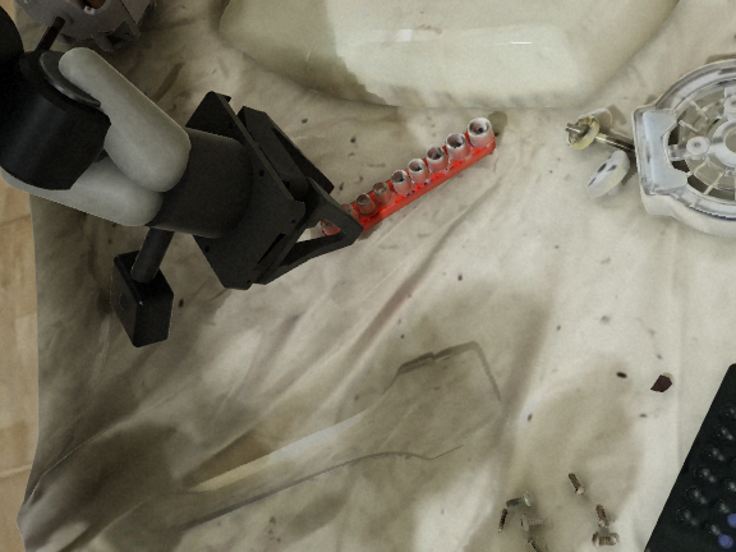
(1) Estimate how far from the lens the white round motor grille @ 667,180 is. Answer in millimeters.
Solution: Roughly 719 millimeters
(2) distance camera point 573,127
Answer in millimeters.
Solution: Roughly 763 millimeters
(3) What's the camera depth reading for the small white knob @ 619,165, in millimeters?
Solution: Roughly 730 millimeters
(4) I'd like the distance from the camera to point 386,201. Answer in millimeters.
Solution: Roughly 776 millimeters
(5) How far away does point 404,444 sit from the point where this was shot, in millimeters?
Solution: Roughly 706 millimeters
(6) Which is the more faraway one, point 348,9 or point 610,321?
Solution: Point 348,9
(7) Depth of point 230,404 from the viewer, in millimeters?
Solution: Roughly 743 millimeters
(8) What's the depth to point 689,289, in millimeters?
Solution: Roughly 706 millimeters
